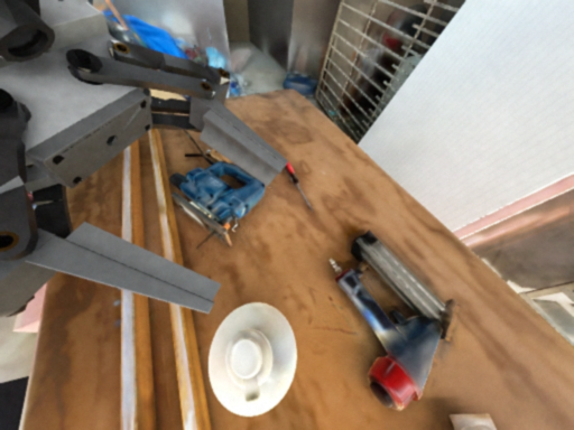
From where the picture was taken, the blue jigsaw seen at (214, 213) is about 38.6 cm away.
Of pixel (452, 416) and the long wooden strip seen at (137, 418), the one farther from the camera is pixel (452, 416).
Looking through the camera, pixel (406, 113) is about 102.8 cm away.
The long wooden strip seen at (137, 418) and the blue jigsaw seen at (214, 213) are 30.2 cm apart.
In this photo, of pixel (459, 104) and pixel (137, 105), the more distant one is pixel (459, 104).
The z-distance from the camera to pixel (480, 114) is 74.3 cm.
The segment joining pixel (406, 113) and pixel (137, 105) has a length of 131.2 cm.
